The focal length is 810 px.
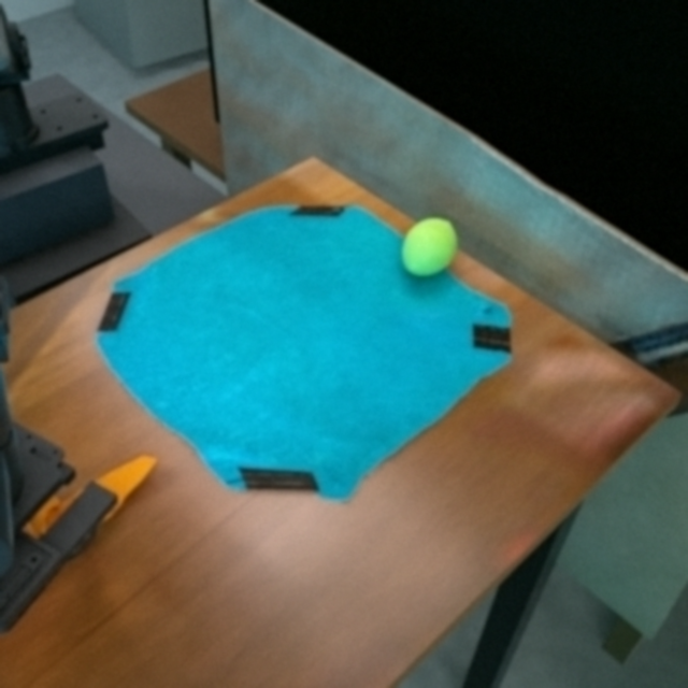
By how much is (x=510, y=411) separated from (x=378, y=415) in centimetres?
10.9

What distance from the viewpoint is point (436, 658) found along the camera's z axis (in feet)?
4.207

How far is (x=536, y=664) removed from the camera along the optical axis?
4.198ft

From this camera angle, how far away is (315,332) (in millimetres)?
721

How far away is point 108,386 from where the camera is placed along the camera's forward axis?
674mm

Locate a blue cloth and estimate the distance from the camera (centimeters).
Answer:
(234, 301), 74.4 centimeters

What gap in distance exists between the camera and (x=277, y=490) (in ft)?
2.000

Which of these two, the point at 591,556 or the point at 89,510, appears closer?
the point at 89,510

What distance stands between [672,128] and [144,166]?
630 millimetres

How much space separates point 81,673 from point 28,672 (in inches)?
1.31

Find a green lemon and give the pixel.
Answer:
(435, 247)

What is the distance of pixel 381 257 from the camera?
79.3cm

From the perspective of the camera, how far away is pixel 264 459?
0.626m

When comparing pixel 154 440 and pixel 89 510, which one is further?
pixel 154 440

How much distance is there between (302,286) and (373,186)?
8.10 inches

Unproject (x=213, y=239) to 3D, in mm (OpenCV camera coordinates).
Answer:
(-130, -104, 805)

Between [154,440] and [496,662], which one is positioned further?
[496,662]

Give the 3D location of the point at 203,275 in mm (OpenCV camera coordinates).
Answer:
(-133, -65, 768)

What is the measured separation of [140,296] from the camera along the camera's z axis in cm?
74.6
